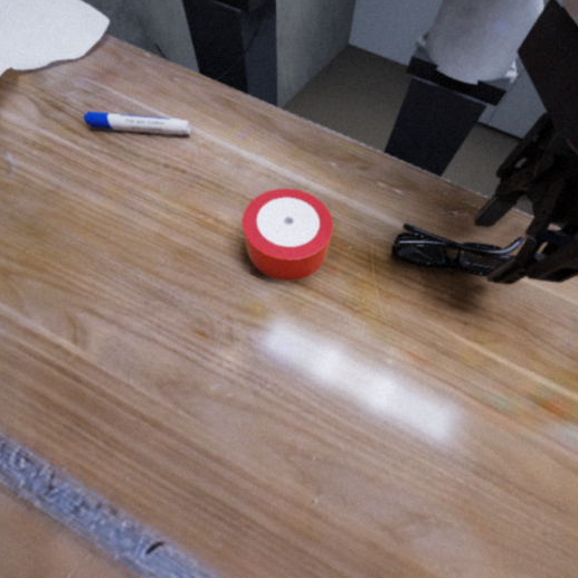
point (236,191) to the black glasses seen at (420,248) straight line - 0.225 m.
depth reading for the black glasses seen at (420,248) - 0.281 m.
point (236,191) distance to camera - 0.315 m.
